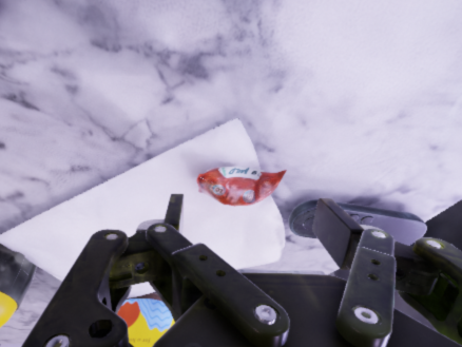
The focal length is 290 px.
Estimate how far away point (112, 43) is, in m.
0.141
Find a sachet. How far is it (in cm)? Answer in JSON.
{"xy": [226, 185], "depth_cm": 18.2}
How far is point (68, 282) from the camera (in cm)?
8.6
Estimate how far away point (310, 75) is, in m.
0.154
